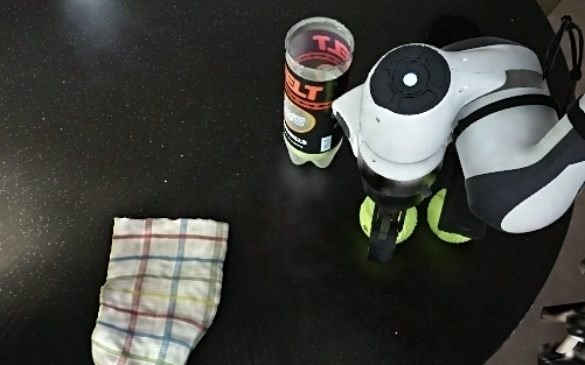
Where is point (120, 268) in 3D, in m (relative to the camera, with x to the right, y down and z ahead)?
(-0.203, 0.102, 1.155)

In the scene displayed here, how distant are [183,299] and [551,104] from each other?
47.8 cm

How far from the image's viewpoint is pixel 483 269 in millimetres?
1180

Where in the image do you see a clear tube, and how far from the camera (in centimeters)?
(324, 48), 114.8 centimeters

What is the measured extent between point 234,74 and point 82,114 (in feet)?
0.692

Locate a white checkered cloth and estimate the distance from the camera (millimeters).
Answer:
[169, 294], 1128 millimeters

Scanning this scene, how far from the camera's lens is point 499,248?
1.196 m

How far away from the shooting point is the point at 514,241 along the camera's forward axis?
47.33 inches

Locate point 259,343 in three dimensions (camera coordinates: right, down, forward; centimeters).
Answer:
(-3.7, 18.4, 112.1)

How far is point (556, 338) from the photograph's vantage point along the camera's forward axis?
1957 millimetres

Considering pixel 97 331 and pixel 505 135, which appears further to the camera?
pixel 97 331

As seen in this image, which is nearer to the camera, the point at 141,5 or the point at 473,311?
the point at 473,311

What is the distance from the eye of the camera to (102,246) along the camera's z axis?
1180mm

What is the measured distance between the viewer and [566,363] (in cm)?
120.3

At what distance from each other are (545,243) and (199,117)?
469mm

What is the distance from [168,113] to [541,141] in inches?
23.38

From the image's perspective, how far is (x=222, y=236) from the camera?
1.181 meters

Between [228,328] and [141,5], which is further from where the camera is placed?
[141,5]

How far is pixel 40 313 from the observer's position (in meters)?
1.131
